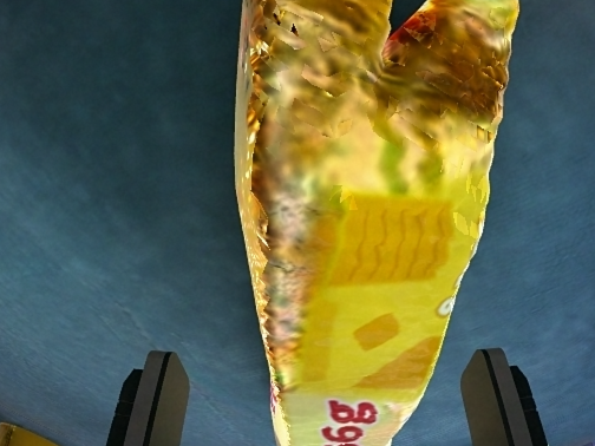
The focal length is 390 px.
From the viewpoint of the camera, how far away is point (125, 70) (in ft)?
0.313

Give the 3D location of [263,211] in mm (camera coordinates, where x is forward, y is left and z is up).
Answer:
(55, 5, 2)

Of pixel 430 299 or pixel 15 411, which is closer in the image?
pixel 430 299

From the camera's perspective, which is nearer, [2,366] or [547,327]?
[547,327]

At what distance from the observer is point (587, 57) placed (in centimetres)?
8.6

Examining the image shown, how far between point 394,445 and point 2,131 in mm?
301

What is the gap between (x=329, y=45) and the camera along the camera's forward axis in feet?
0.165

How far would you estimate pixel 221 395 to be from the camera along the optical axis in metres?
0.203

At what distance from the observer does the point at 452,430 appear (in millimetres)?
240

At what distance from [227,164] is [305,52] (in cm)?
6.8

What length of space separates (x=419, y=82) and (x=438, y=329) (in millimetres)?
52

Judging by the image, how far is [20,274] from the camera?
14.8 centimetres

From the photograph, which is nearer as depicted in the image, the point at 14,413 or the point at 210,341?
the point at 210,341

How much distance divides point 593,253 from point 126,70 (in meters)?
0.184

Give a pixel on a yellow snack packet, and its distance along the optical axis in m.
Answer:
(340,164), 0.052 m

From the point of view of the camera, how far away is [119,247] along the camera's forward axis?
135mm

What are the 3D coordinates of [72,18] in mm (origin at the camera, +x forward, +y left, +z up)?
(85, 62, 56)

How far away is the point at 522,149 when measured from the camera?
0.350 ft
